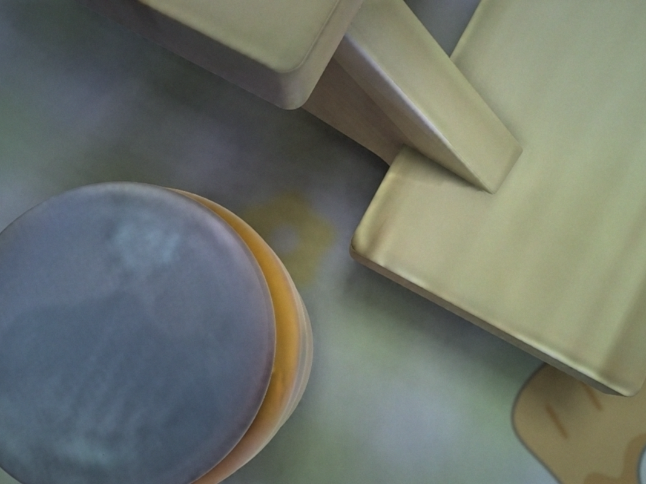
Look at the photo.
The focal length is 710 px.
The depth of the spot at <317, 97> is 18 cm.
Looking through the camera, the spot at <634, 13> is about 18 cm away.
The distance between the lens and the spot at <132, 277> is 13 cm.
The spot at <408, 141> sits 17 cm from the camera.
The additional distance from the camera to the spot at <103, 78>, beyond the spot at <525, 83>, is 5 cm.
